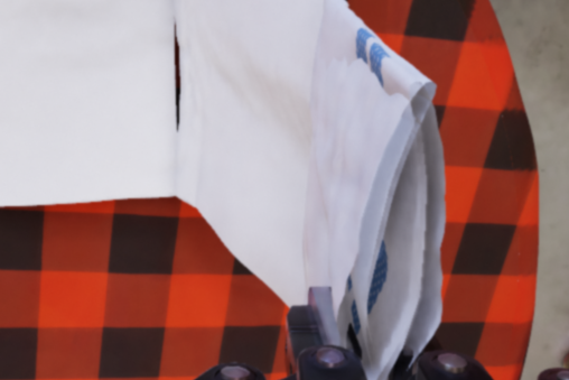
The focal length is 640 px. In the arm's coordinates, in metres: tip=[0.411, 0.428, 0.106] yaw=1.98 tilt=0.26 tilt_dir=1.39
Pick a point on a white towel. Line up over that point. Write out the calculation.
White towel: pixel (90, 101)
Where the gripper would land: (331, 296)
Error right in the picture ≈ -0.063 m
Error up in the picture ≈ 0.009 m
Picture right, in the arm's axes = (cos(yaw), sin(yaw)) = (cos(1.98), sin(1.98)) = (-0.398, 0.917)
Picture up, in the arm's axes = (-sin(yaw), cos(yaw)) = (-0.917, -0.398)
Move = error right × picture right + error up × picture up = -0.063 × (-0.398, 0.917) + 0.009 × (-0.917, -0.398) = (0.017, -0.061) m
Goal = tip + move = (0.411, 0.428) + (0.017, -0.061) = (0.428, 0.367) m
Distance to move = √(0.017² + (-0.061)²) = 0.063 m
Lined up before moving (within 0.02 m)? 0.063 ≥ 0.02, so no
